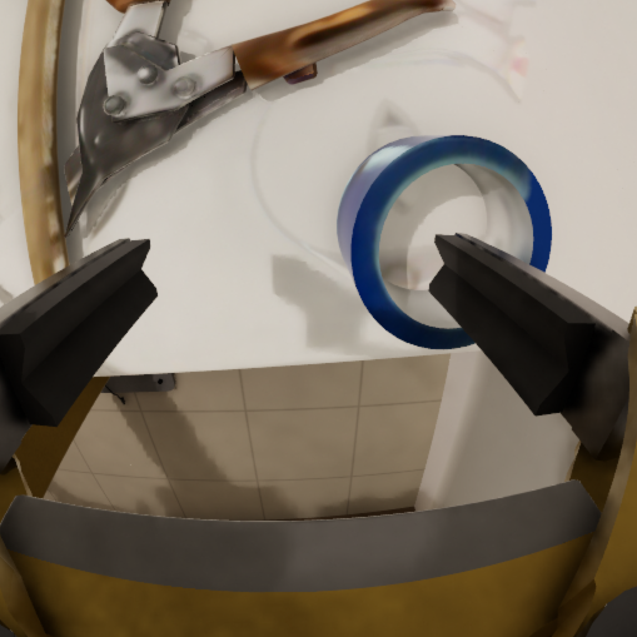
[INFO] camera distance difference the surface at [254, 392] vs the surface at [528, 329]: 109.0 cm.
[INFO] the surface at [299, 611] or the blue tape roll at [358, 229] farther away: The blue tape roll at [358, 229].
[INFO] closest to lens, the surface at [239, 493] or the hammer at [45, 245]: The hammer at [45, 245].
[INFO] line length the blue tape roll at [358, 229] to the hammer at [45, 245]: 17.0 cm.
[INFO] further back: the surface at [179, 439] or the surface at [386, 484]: The surface at [386, 484].
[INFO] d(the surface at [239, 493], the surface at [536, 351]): 157.6 cm.
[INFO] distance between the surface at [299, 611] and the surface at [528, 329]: 7.3 cm.
